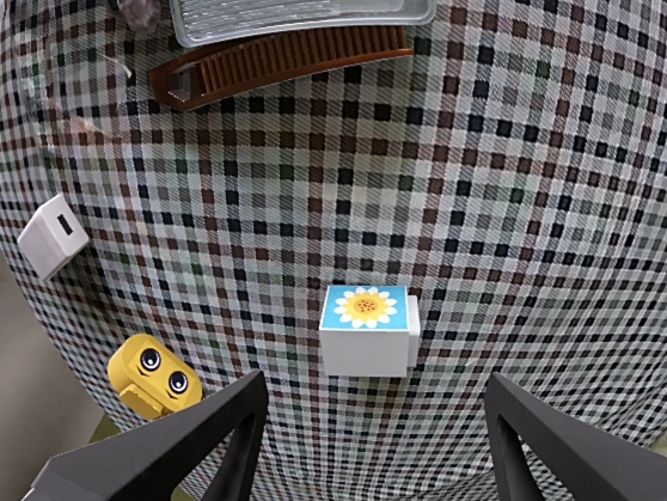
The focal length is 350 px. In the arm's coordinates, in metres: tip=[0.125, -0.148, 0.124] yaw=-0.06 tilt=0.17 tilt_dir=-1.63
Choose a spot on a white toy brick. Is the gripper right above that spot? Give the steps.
White toy brick: pixel (383, 341)
Going straight down, the gripper lands at: (378, 273)
Offset right in the image ≈ 0.003 m
Offset up in the image ≈ -0.013 m
Image right, in the arm's axes = (cos(yaw), sin(yaw)) = (cos(-0.06), sin(-0.06)) = (0.998, -0.060)
Image up, in the arm's axes = (-sin(yaw), cos(yaw)) = (0.060, 0.998)
Move = offset right × image right + offset up × image up = 0.003 × (0.998, -0.060) + (-0.013) × (0.060, 0.998) = (0.002, -0.013) m
Goal = tip + move = (0.125, -0.148) + (0.002, -0.013) = (0.127, -0.161) m
Distance to move = √(0.002² + (-0.013)²) = 0.013 m
Lined up (within 0.02 m)? 0.013 < 0.02, so yes
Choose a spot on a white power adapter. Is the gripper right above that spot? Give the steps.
White power adapter: pixel (53, 233)
Going straight down, the gripper lands at: (378, 273)
Offset right in the image ≈ -0.179 m
Offset up in the image ≈ 0.033 m
Image right, in the arm's axes = (cos(yaw), sin(yaw)) = (cos(-0.06), sin(-0.06)) = (0.998, -0.060)
Image up, in the arm's axes = (-sin(yaw), cos(yaw)) = (0.060, 0.998)
Move = offset right × image right + offset up × image up = -0.179 × (0.998, -0.060) + 0.033 × (0.060, 0.998) = (-0.177, 0.044) m
Goal = tip + move = (0.125, -0.148) + (-0.177, 0.044) = (-0.052, -0.104) m
Distance to move = √((-0.177)² + 0.044²) = 0.182 m
Lined up (within 0.02 m)? 0.182 ≥ 0.02, so no
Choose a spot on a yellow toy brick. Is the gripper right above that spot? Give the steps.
Yellow toy brick: pixel (133, 368)
Going straight down, the gripper lands at: (378, 273)
Offset right in the image ≈ -0.151 m
Offset up in the image ≈ -0.056 m
Image right, in the arm's axes = (cos(yaw), sin(yaw)) = (cos(-0.06), sin(-0.06)) = (0.998, -0.060)
Image up, in the arm's axes = (-sin(yaw), cos(yaw)) = (0.060, 0.998)
Move = offset right × image right + offset up × image up = -0.151 × (0.998, -0.060) + (-0.056) × (0.060, 0.998) = (-0.154, -0.047) m
Goal = tip + move = (0.125, -0.148) + (-0.154, -0.047) = (-0.029, -0.195) m
Distance to move = √((-0.154)² + (-0.047)²) = 0.161 m
Lined up (within 0.02 m)? 0.161 ≥ 0.02, so no
